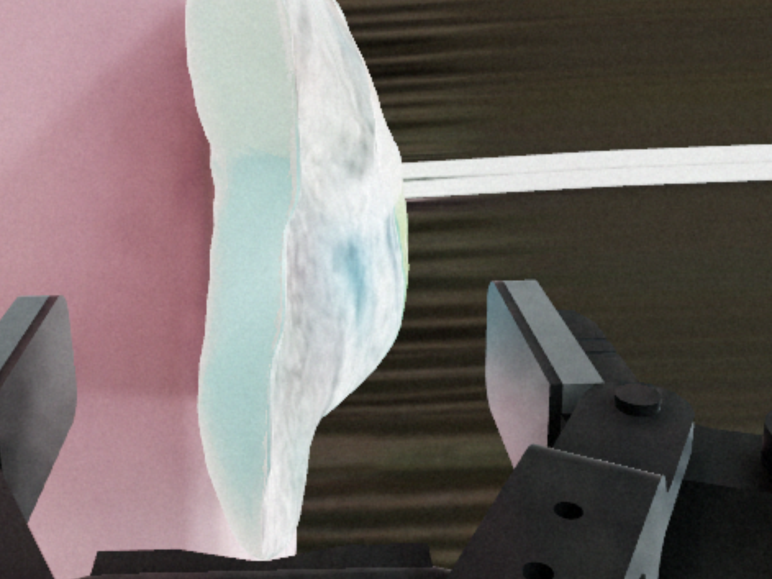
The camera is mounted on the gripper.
please estimate depth for point <343, 287>
Answer: about 17.3 centimetres
Does point <343, 287> appear on the right-hand side relative to the gripper?
Answer: yes
Point <253, 258> is the target. How far do I shift sideways and vertically to align?
Answer: left: 0.4 centimetres and up: 1.1 centimetres
To aim the TCP right at point <315, 232>, is that up or down in the image?
Answer: up
